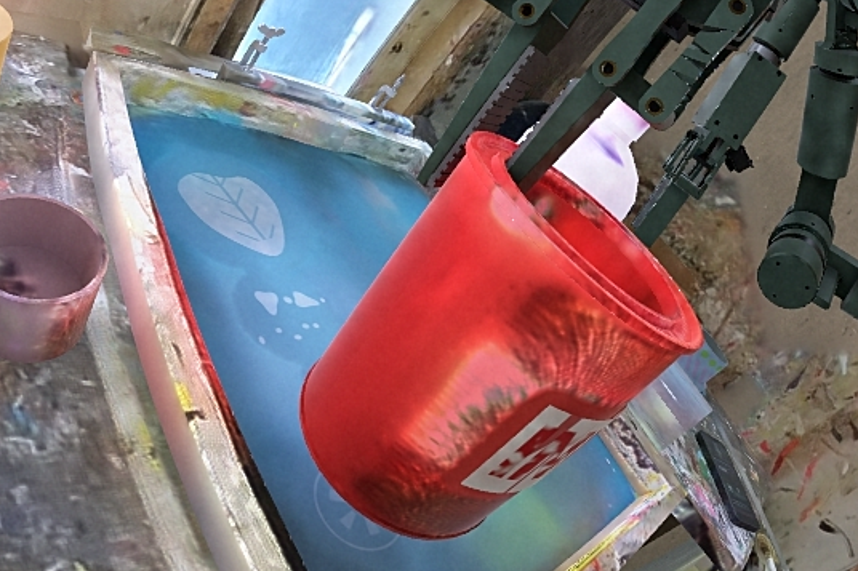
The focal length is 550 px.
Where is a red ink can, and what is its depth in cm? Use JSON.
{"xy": [426, 427], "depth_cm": 18.7}
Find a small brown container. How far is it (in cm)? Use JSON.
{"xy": [13, 311], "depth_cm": 19.5}
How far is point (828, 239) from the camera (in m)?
0.492
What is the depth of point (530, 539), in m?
0.371
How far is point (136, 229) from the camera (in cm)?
28.6
